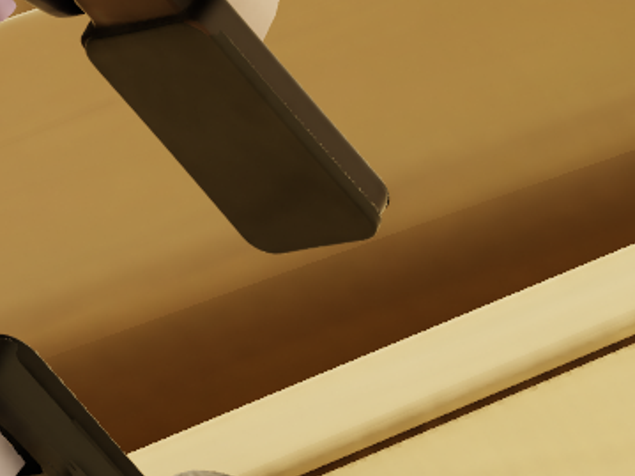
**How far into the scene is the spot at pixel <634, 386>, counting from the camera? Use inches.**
25.1 inches

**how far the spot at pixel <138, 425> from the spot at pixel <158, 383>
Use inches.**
0.3 inches

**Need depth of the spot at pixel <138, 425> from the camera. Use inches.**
29.3 inches

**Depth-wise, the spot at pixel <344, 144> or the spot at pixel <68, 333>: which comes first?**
the spot at pixel <344, 144>

